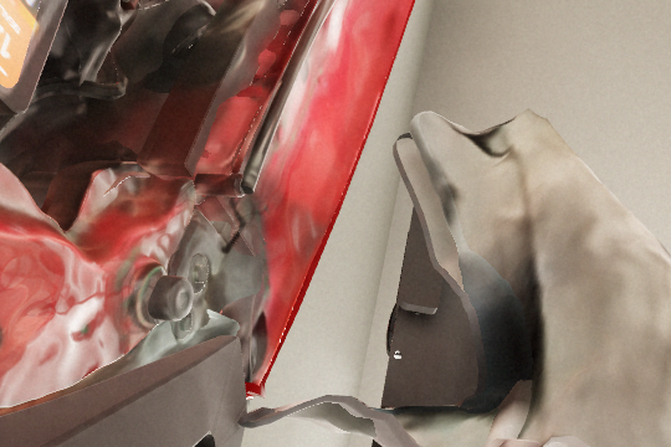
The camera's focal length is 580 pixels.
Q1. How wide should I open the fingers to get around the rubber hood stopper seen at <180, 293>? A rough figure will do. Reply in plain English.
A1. Around 2 centimeters, I'd say.

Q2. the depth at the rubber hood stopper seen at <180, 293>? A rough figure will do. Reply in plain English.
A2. The rubber hood stopper seen at <180, 293> sits about 27 centimeters away.

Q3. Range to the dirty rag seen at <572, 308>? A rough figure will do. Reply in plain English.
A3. Roughly 8 centimeters.

